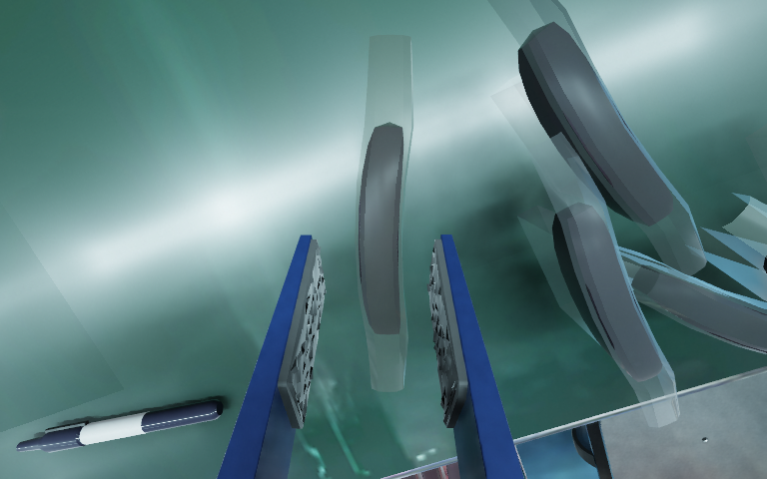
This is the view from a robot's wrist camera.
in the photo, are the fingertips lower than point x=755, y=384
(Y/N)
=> N.
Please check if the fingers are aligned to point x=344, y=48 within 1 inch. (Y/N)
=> N.
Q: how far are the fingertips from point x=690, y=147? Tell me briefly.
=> Right now, point x=690, y=147 is 7.2 inches from the gripper tips.
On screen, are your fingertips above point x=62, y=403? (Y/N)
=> Y.
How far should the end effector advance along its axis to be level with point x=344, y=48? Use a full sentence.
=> The fingertips would come level with point x=344, y=48 after a forward move of 4.1 inches.
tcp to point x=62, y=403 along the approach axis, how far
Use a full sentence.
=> Measured along the approach axis, the fingertips are short of point x=62, y=403 by 0.5 inches.
